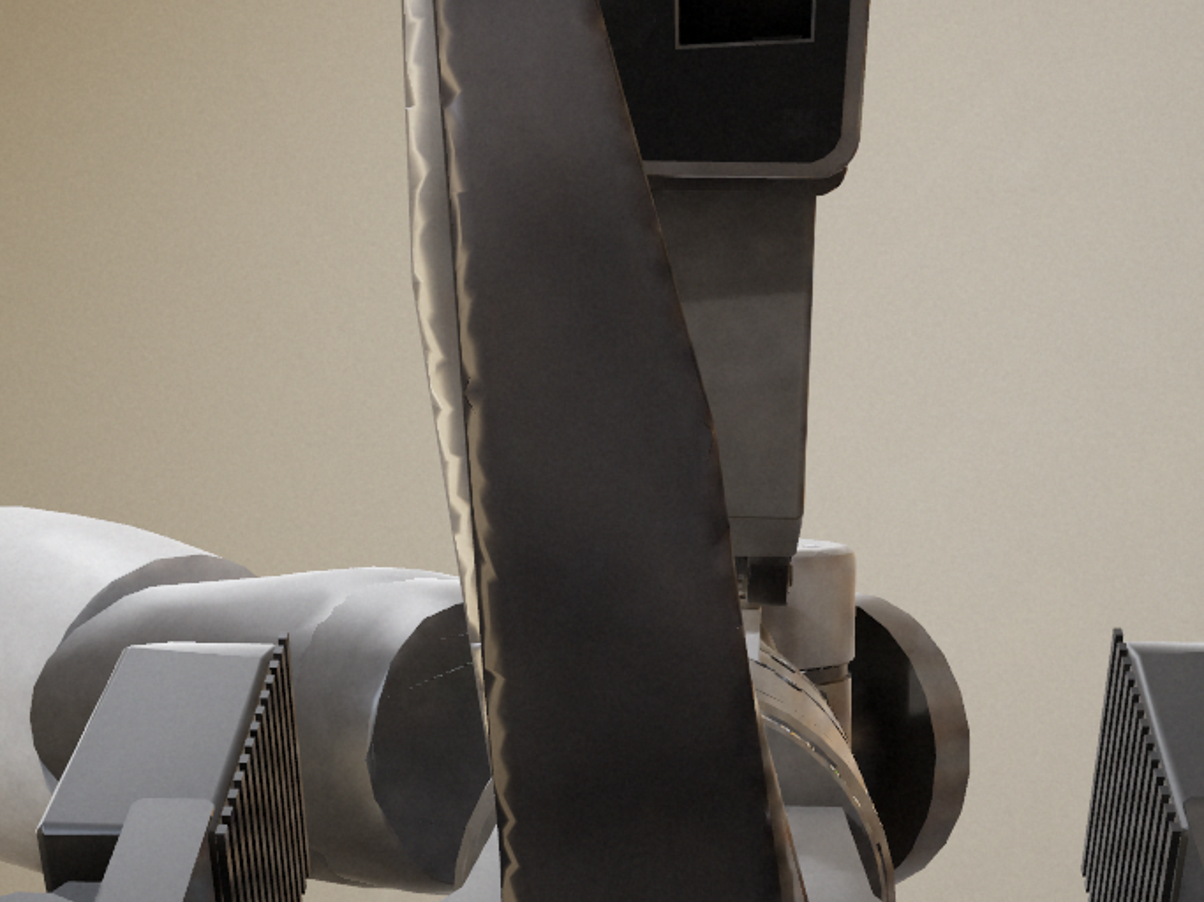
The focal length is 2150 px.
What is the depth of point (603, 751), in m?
0.115
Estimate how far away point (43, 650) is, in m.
0.488
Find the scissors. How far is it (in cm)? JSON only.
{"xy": [506, 261], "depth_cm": 11.2}
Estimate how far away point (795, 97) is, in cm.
25.6
